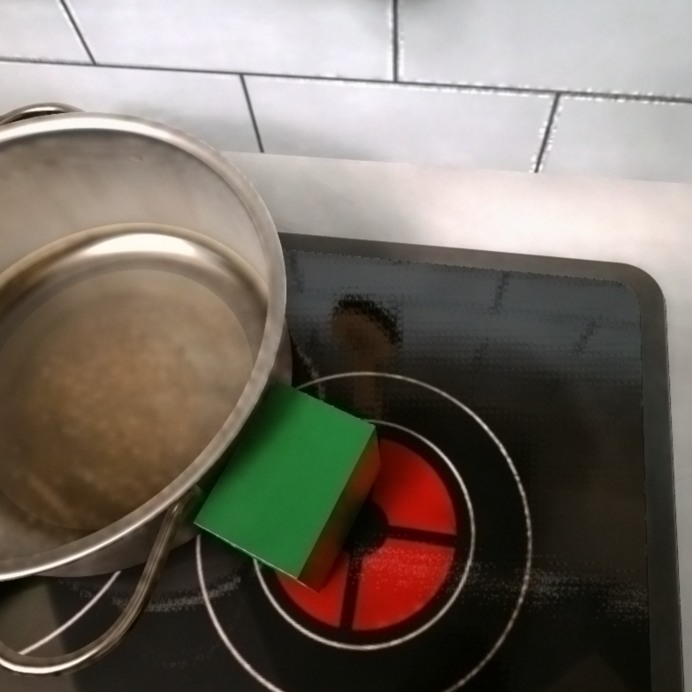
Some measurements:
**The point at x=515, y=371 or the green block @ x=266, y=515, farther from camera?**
The point at x=515, y=371.

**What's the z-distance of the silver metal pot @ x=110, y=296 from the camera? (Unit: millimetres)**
215 millimetres.

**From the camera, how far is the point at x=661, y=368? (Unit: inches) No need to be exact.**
7 inches.

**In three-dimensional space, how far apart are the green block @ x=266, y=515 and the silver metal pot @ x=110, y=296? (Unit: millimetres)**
107 millimetres.

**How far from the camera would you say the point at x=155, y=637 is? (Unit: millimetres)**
171 millimetres.

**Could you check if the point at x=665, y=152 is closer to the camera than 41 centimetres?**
Yes.

